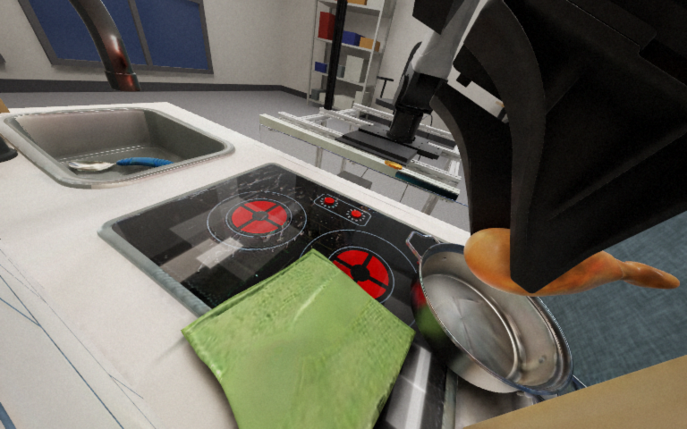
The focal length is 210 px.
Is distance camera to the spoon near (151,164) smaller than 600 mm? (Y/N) Y
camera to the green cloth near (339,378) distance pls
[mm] 110
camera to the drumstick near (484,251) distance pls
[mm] 114
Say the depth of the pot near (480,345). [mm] 148
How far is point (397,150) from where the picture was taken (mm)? 436
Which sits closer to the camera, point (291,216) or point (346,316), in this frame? point (346,316)
